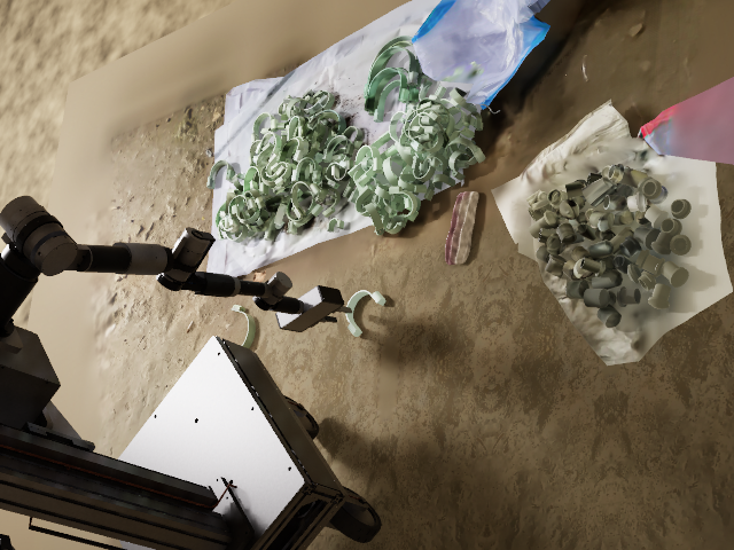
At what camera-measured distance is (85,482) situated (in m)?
2.806

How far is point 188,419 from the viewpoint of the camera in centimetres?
329.8

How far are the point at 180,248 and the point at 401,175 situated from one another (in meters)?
0.786

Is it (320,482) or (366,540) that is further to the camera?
(366,540)

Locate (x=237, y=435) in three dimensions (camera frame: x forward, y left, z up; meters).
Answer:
(3.160, 0.291, -0.363)

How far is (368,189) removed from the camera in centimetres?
361.6

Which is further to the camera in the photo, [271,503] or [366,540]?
[366,540]

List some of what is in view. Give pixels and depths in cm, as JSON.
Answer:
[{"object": "translucent sack", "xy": [470, 53], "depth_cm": 362.5}, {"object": "large green clip", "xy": [369, 104], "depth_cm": 378.2}]

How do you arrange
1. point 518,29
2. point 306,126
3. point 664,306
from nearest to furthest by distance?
1. point 664,306
2. point 518,29
3. point 306,126

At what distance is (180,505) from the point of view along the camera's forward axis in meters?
2.995

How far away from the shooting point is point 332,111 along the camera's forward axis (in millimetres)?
3915

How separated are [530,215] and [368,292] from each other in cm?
49.2

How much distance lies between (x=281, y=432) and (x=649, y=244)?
90.2 centimetres

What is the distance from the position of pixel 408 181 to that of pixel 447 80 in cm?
27.8

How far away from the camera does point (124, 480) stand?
9.516 feet

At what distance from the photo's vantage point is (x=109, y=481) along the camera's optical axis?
287.6 cm

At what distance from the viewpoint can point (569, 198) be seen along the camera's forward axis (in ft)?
10.547

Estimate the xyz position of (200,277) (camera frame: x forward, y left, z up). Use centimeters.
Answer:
(311.7, 37.1, -0.6)
